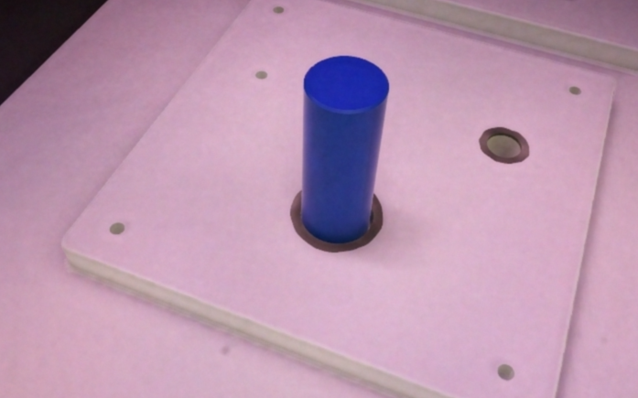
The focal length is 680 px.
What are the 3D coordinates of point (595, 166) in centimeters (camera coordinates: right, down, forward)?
(7.0, -0.8, 17.0)

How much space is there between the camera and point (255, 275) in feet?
0.485

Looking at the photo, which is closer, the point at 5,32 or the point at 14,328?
the point at 14,328

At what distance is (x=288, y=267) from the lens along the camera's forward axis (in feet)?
0.490

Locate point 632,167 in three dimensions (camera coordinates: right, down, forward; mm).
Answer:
(84, -8, 182)

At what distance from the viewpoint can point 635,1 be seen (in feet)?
0.706

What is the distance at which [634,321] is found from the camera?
153 mm

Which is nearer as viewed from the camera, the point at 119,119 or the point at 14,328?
the point at 14,328

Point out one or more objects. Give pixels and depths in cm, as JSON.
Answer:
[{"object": "short blue cylinder", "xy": [333, 155], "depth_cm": 13.1}]

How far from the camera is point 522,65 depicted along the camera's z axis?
194 mm

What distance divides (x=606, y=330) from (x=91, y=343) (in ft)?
0.373

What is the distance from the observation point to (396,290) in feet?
0.480

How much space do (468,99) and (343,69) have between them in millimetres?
66

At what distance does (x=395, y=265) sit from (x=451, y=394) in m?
0.031

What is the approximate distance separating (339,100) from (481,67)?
84 mm

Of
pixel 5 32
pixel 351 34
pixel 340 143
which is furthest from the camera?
pixel 5 32

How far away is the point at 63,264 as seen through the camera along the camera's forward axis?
0.158 metres

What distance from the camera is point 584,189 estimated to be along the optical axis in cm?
16.6
